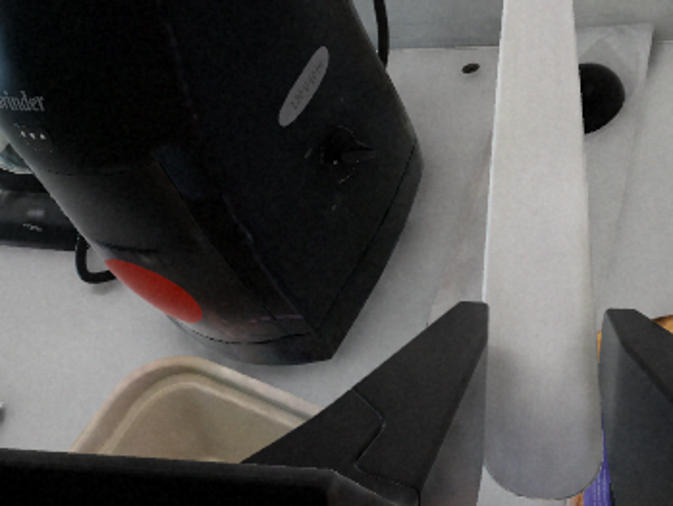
The depth of the black coffee grinder @ (269, 120) is 329 mm.
Between point (411, 221) and point (672, 311), the object deeper in the scene is point (411, 221).
Comparing how far point (419, 226) and point (508, 462) are from the camera, the nearer is point (508, 462).
The depth gap between the white plastic fork @ (525, 221) and the farther point (336, 300) is 278 mm.
